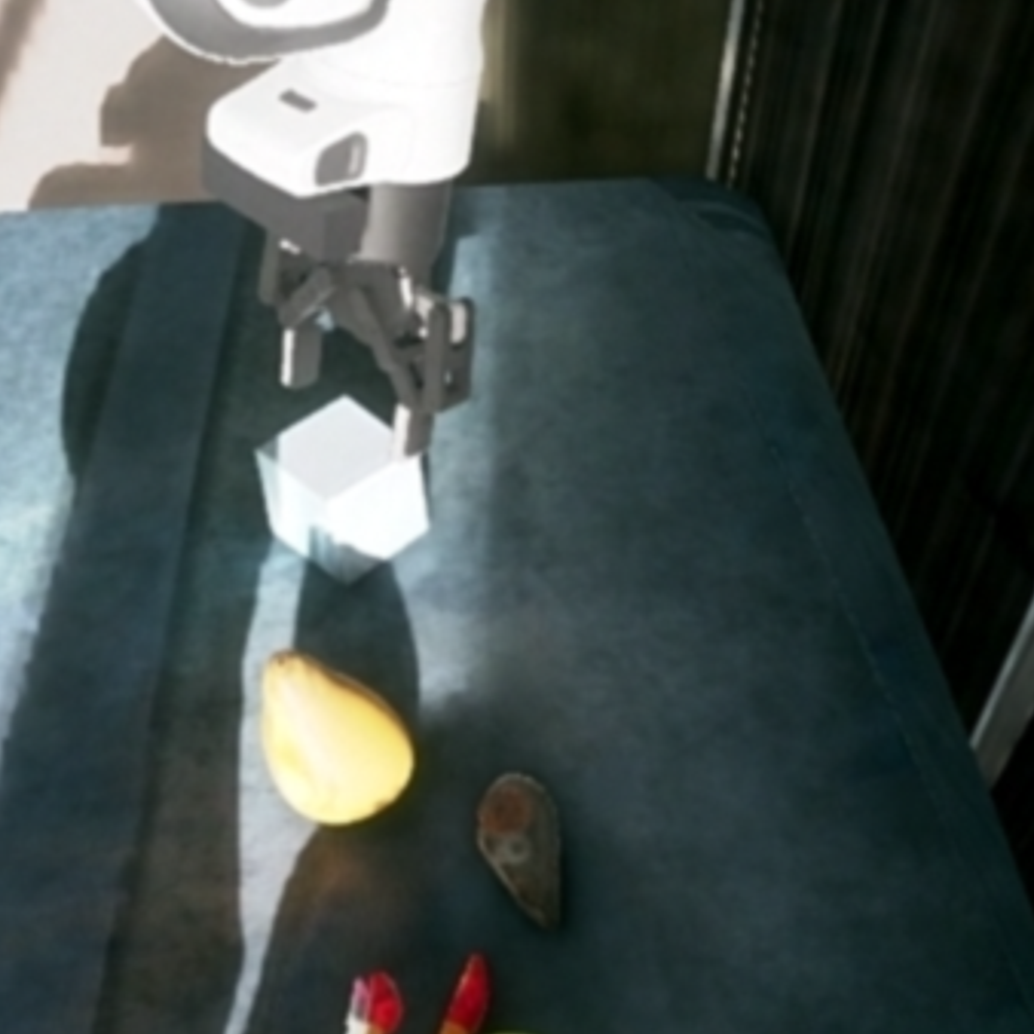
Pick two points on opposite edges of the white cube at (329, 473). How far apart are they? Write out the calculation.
Real span: about 9.6 cm
Edge pixels: (295, 425), (388, 555)
Span in the image = sqrt((388 - 295)^2 + (555 - 425)^2) = 160 px
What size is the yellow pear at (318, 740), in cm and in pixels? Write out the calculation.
Real span: about 8.4 cm
Edge pixels: (263, 711), (403, 785)
Span in the image = sqrt((403 - 263)^2 + (785 - 711)^2) = 158 px
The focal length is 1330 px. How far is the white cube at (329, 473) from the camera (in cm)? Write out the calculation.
Depth = focal length * real span / span in the image = 1330 * 9.6 / 160 = 79.8 cm
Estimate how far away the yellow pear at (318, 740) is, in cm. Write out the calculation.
Depth = focal length * real span / span in the image = 1330 * 8.4 / 158 = 70.7 cm
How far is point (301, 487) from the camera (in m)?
0.775
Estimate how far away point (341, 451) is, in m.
0.790
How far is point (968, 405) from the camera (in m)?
0.902
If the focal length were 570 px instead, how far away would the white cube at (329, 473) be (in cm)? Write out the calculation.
Depth = focal length * real span / span in the image = 570 * 9.6 / 160 = 34.2 cm
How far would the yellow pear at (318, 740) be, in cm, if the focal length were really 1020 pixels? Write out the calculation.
Depth = focal length * real span / span in the image = 1020 * 8.4 / 158 = 54.2 cm
